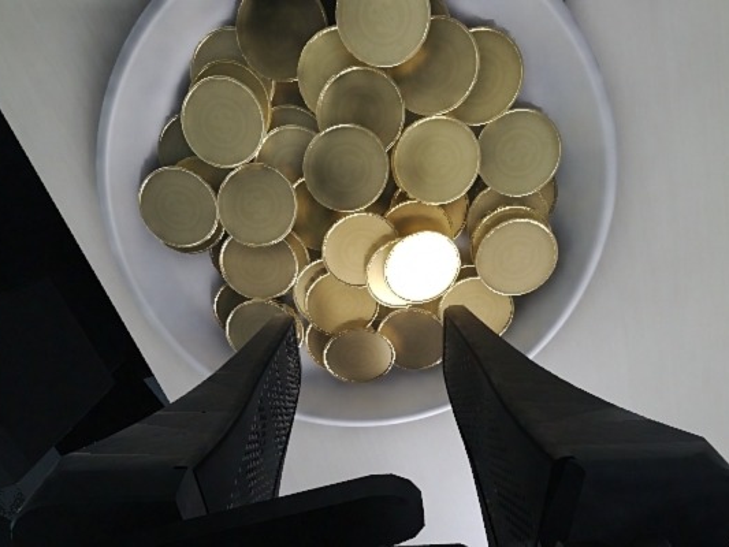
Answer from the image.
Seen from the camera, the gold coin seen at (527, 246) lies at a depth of 172 mm.
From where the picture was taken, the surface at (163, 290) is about 179 mm away.
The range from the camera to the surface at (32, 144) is 169 mm.
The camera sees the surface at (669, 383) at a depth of 208 mm.
